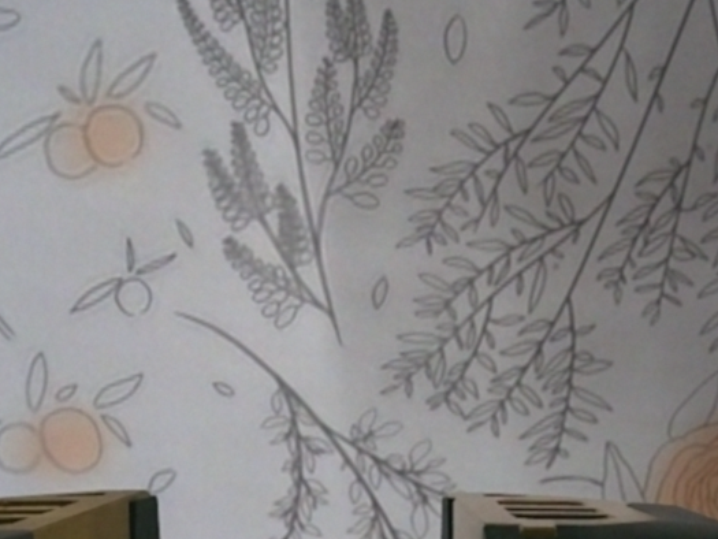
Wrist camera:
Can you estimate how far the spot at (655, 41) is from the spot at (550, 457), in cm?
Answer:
Estimated: 8.0 centimetres.
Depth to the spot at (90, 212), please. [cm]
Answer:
Maybe 27.7 centimetres.
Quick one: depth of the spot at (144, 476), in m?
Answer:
It's about 0.292 metres away.
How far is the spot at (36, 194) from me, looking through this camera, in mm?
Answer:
About 276 millimetres.
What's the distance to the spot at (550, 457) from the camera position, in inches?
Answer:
11.6 inches.
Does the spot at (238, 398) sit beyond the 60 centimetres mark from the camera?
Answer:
No.
